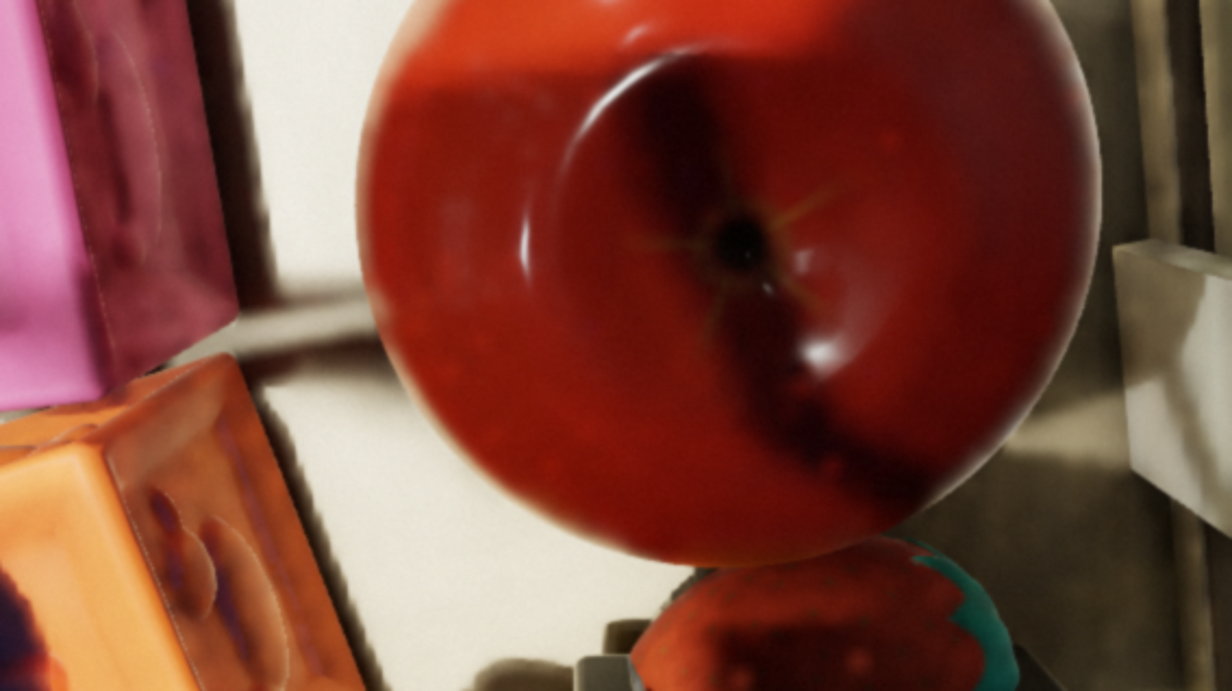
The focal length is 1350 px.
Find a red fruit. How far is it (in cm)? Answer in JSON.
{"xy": [746, 59], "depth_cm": 11.0}
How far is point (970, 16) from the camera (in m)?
0.11
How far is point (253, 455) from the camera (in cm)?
18.2
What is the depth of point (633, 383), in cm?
11.9
